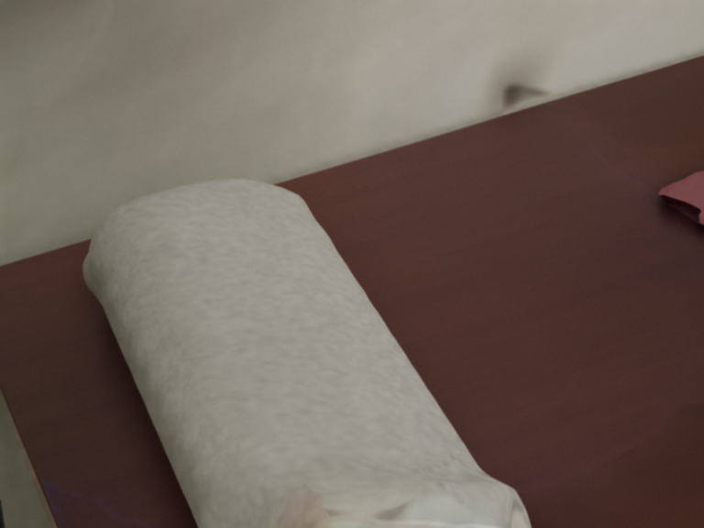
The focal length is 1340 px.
point (x=153, y=520) observed depth (cm): 66
deeper of point (x=439, y=505) and point (x=689, y=313): point (x=689, y=313)
the rolled white towel seen at (x=301, y=401) depth estimate (cm): 60
point (x=391, y=236) depth (from camera) (cm): 84
distance to point (x=333, y=188) minus distance to point (x=322, y=365) (cm): 27
